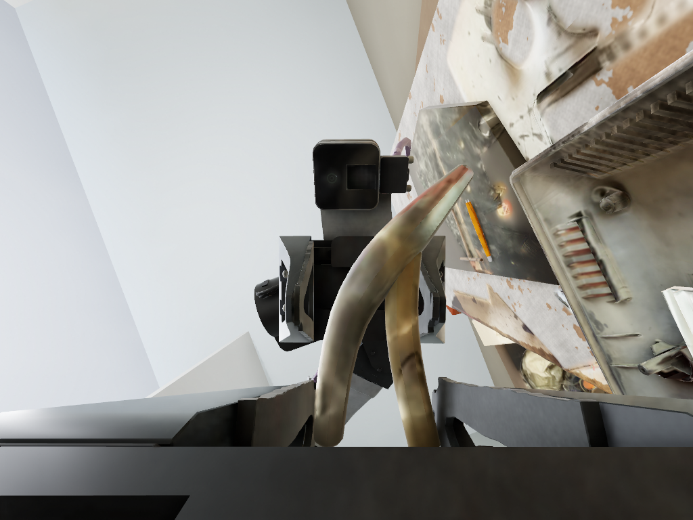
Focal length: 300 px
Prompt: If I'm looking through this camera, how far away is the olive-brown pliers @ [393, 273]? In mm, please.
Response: 85

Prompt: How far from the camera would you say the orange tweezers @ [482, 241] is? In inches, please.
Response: 18.1

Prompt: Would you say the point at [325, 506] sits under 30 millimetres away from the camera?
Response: yes

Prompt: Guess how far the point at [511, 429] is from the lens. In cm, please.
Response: 5.4

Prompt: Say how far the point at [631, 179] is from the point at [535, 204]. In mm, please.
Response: 65

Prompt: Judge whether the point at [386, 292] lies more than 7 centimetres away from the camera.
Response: yes

